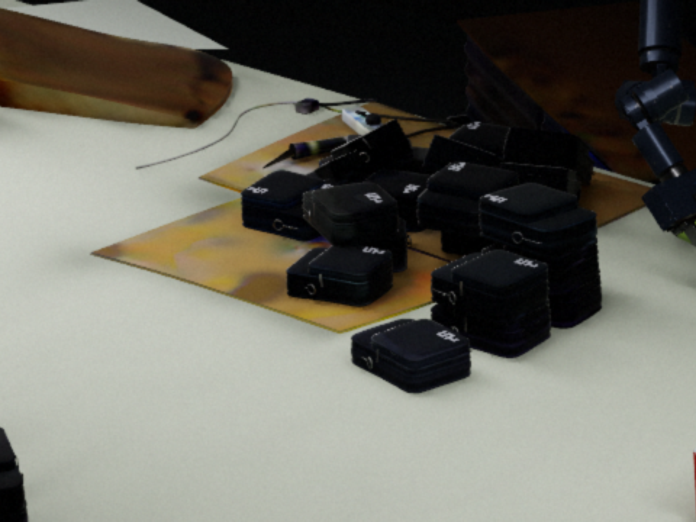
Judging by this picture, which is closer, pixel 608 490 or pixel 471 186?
pixel 608 490

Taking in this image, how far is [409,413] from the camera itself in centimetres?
435.3

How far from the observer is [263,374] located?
4.501m

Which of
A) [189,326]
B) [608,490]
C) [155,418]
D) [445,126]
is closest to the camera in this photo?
[608,490]

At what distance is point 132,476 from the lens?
164.36 inches

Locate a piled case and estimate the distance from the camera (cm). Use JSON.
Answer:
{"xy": [363, 150], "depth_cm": 509.9}

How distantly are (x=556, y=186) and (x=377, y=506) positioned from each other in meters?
1.104

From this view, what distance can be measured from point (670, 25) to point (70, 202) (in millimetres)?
1204

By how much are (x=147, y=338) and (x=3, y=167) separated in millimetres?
906

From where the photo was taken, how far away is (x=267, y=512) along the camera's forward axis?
13.309 feet

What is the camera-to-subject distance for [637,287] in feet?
15.742

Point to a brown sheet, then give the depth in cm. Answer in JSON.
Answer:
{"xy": [209, 237], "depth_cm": 504.8}

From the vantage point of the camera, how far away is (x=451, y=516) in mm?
4031

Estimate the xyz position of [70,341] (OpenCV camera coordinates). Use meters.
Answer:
(-0.477, 0.138, 4.640)

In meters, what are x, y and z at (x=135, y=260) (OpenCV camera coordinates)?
(-0.390, -0.001, 4.953)

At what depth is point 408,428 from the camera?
4.305 m

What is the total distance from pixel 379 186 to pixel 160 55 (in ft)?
3.825

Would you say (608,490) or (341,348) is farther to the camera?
(341,348)

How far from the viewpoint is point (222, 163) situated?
541.4cm
